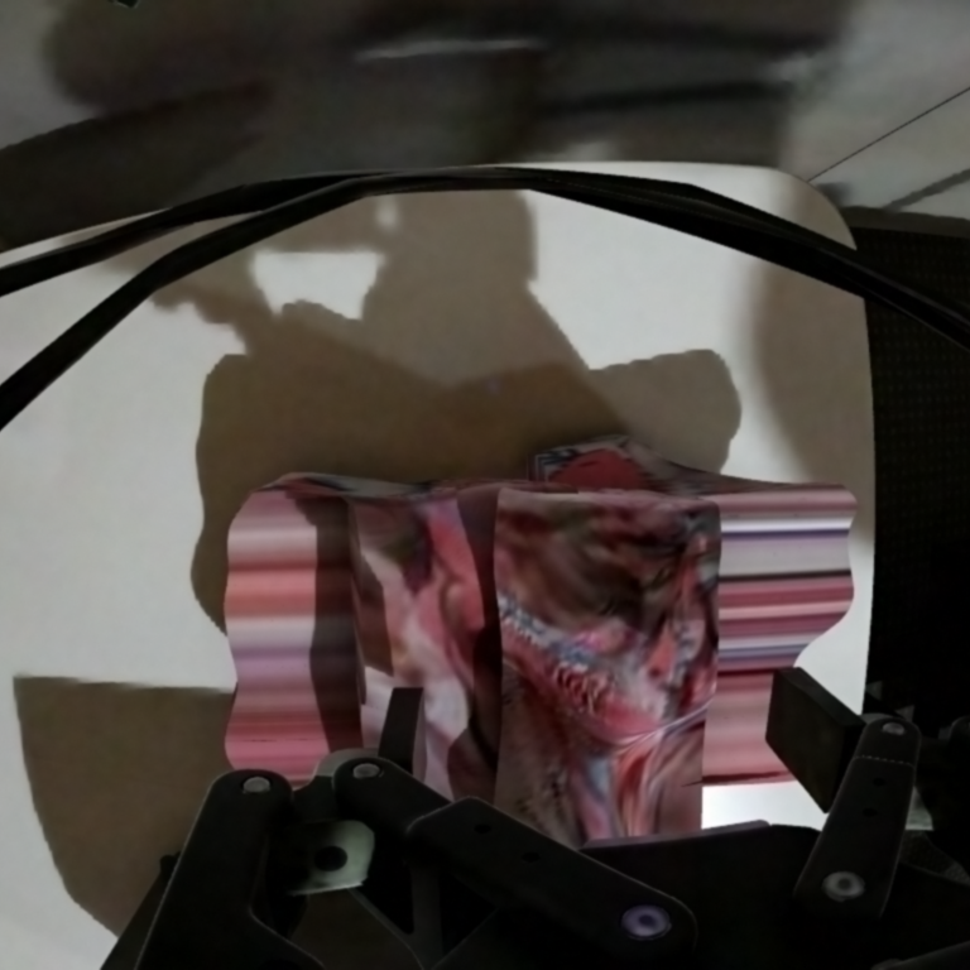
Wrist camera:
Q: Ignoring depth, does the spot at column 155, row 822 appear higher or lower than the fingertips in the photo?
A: lower
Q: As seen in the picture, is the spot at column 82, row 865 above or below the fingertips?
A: below
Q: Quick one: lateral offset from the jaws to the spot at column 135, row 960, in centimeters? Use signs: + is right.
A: -17.3
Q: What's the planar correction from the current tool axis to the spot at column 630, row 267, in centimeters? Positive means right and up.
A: (3.3, 13.4)
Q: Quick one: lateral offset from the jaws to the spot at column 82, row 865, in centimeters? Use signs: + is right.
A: -25.3
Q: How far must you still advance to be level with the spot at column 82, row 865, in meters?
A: 0.100
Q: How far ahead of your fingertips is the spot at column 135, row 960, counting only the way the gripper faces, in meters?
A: 0.018
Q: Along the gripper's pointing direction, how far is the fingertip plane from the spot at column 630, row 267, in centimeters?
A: 10.9
